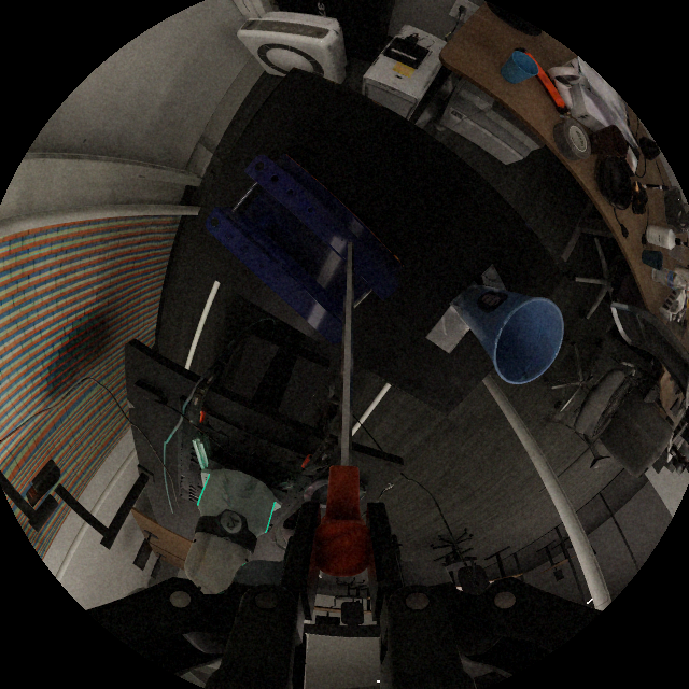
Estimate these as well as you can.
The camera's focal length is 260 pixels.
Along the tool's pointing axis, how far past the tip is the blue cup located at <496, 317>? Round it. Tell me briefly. Around 14 cm forward.
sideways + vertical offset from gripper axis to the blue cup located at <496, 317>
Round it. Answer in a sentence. Move 14 cm to the right and 8 cm up.
